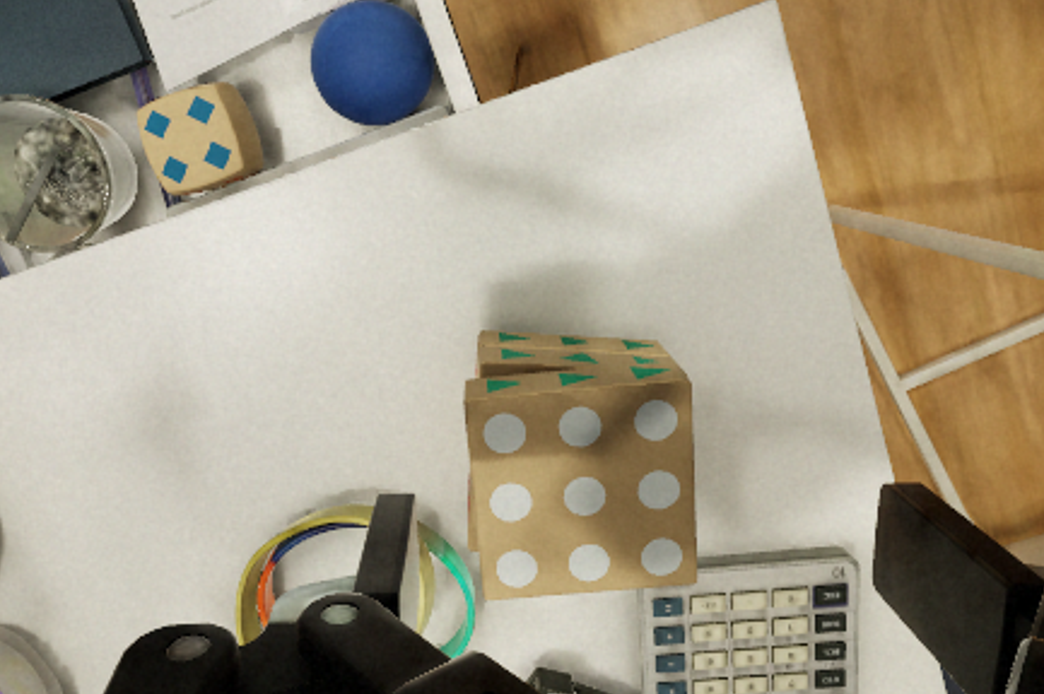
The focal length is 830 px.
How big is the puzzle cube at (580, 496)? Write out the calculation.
Real size: about 7.3 cm
Endpoints: (575, 335), (584, 592)
Size in the image = sqrt((584 - 575)^2 + (592 - 335)^2) = 257 px
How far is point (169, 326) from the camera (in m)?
0.26
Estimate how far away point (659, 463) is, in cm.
20.6
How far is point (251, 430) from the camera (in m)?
0.27
